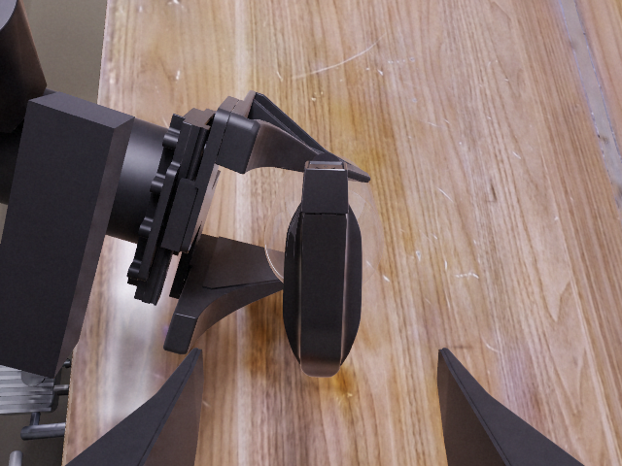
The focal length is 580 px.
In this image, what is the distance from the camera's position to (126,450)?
13.0 cm

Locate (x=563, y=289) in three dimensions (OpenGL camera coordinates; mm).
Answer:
(211, -47, -482)

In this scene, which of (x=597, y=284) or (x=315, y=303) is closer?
(x=315, y=303)

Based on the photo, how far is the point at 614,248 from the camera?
20.12 inches

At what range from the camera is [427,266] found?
18.15 inches

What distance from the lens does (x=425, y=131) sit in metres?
0.511

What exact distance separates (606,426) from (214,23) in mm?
458

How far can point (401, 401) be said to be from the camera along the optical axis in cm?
41.5

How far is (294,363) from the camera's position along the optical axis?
40.8 cm

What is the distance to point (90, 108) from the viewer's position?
0.601 ft

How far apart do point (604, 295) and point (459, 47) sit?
0.868ft

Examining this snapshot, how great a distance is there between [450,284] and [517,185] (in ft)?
0.399

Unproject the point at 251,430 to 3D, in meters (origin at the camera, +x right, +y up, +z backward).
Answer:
(-0.040, -0.132, -0.385)

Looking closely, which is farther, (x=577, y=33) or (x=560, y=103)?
(x=577, y=33)

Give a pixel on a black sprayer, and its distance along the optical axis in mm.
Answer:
[329, 233], 194 mm

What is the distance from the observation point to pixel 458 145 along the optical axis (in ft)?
1.684

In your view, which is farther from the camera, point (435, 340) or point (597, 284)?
point (597, 284)

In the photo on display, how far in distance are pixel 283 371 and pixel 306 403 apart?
0.089 ft
